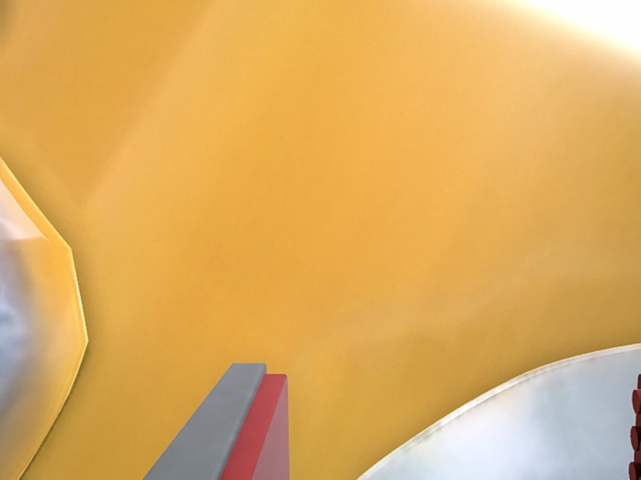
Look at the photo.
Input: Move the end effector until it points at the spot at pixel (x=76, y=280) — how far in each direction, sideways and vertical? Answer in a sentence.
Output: 7.2 centimetres left and 0.9 centimetres up should do it.
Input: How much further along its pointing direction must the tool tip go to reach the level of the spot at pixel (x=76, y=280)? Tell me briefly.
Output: Looks like 5.2 centimetres.
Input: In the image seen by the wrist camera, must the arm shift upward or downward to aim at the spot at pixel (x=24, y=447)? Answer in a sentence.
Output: Nudge it down.
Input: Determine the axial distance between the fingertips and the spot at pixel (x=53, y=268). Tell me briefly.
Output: About 4.7 centimetres.
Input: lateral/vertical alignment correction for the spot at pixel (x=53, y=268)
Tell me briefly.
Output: Approximately 7.4 centimetres left and 1.3 centimetres up.
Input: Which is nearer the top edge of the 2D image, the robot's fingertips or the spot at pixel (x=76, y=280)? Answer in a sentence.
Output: The spot at pixel (x=76, y=280) is nearer the top of the 2D image than the robot's fingertips.
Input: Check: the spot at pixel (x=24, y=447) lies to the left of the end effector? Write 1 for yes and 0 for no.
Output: 1
